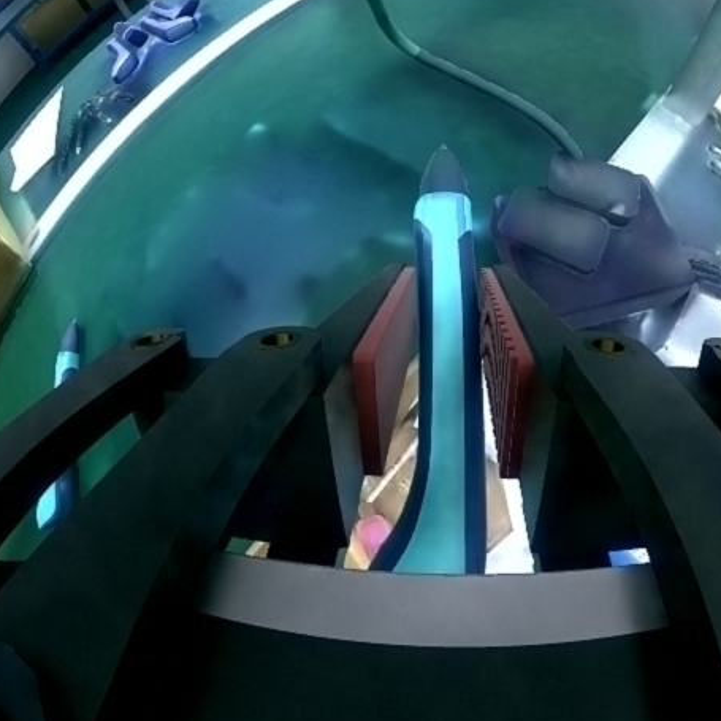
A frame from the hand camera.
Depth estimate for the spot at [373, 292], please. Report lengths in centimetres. 8.8
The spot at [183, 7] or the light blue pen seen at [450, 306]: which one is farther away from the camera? spot at [183, 7]
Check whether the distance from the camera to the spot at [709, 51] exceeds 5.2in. yes
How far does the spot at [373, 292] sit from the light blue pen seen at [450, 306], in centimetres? 3.6
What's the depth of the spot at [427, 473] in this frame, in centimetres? 10.6
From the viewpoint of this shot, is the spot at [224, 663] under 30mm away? yes
